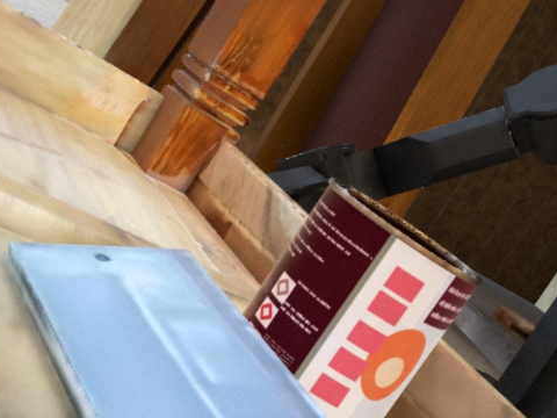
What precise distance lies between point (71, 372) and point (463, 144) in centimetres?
99.0

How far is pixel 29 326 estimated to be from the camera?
362mm

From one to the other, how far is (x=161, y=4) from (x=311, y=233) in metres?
1.813

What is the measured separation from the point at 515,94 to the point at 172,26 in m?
1.213

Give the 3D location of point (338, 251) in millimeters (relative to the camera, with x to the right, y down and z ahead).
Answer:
(33, 23, 439)

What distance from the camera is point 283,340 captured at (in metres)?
0.445

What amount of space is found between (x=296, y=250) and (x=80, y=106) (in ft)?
1.403

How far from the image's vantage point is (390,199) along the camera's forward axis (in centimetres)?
235.6

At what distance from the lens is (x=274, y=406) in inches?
13.68

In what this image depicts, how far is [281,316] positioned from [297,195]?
678 mm

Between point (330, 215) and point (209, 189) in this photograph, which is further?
point (209, 189)

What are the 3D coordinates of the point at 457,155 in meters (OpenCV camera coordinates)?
(0.277, -0.083, 1.230)

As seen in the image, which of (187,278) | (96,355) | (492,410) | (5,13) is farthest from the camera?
(5,13)

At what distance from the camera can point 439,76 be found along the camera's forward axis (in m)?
2.256

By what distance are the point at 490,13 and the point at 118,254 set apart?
198.1 cm

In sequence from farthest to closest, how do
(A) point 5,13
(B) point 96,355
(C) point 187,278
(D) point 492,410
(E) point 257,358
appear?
(A) point 5,13
(D) point 492,410
(C) point 187,278
(E) point 257,358
(B) point 96,355

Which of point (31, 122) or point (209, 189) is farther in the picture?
point (209, 189)

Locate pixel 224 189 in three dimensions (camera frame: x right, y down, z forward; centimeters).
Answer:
(-5.3, -1.9, 78.5)

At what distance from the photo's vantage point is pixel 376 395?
44.9 cm

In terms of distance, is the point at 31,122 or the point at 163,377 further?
the point at 31,122

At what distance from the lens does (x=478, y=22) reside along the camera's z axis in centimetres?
221.5

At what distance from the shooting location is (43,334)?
1.155 feet

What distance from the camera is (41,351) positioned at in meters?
0.348
